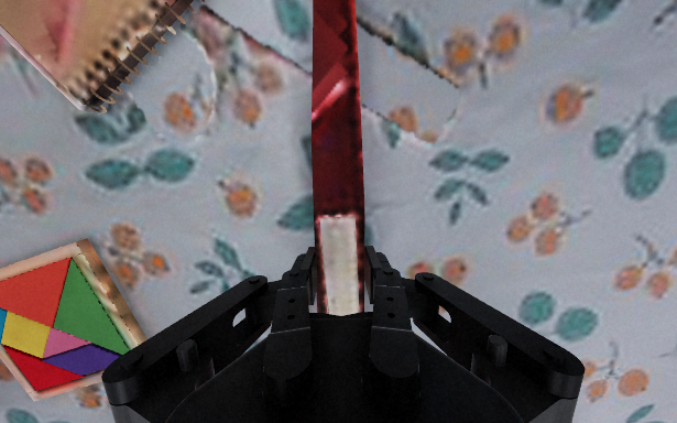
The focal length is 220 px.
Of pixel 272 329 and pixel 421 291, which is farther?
pixel 421 291

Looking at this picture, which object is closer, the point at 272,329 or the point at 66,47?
the point at 272,329

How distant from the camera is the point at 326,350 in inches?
2.62

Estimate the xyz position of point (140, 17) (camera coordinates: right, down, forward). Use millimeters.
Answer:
(-119, -117, 131)

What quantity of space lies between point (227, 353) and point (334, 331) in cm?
4.6

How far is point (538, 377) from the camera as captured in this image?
0.197ft

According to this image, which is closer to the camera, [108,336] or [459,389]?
[459,389]

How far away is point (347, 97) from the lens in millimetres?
118

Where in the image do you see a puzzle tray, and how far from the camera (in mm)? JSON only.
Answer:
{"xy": [102, 279], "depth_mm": 173}

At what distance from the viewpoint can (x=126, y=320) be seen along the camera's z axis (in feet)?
0.59

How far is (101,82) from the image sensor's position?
138 millimetres

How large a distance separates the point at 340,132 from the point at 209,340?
111mm

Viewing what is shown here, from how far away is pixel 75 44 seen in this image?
13.5 cm

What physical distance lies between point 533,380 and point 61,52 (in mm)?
280

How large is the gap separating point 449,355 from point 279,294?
2.90 inches

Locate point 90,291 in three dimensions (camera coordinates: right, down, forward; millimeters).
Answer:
(-193, 62, 173)

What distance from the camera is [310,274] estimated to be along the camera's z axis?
0.392 ft

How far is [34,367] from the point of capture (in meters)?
0.19

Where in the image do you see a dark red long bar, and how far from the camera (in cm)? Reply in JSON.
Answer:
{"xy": [339, 290], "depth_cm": 14.4}
